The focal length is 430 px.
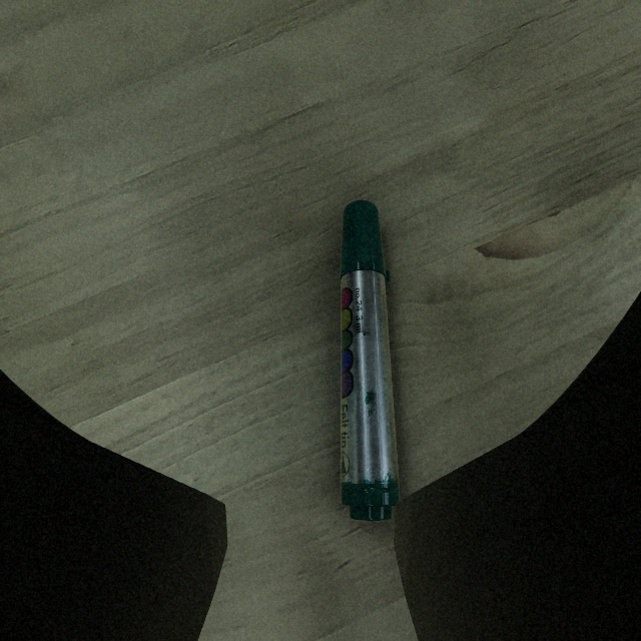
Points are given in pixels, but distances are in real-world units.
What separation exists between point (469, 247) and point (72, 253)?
175 millimetres

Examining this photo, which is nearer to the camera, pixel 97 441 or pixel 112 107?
pixel 97 441

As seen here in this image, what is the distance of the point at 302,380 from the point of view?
0.166 metres

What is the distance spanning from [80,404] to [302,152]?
14.6 centimetres

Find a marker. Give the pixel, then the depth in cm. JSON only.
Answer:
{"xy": [374, 434], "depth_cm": 13.9}

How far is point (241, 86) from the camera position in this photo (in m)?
0.215

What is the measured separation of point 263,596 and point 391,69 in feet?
0.770

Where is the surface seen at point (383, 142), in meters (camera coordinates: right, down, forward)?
(0.029, -0.083, 0.198)

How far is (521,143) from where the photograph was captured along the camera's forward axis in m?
0.192

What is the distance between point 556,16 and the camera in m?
0.214

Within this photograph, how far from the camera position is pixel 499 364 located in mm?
163

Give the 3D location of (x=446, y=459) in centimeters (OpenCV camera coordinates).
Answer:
(4.5, 5.0, 15.4)

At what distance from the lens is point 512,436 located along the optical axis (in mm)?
154

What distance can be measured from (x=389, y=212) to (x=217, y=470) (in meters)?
0.127

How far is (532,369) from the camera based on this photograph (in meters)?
0.161

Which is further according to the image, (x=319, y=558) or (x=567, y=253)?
(x=567, y=253)

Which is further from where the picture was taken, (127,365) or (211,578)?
(127,365)

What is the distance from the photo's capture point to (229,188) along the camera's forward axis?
0.197 metres
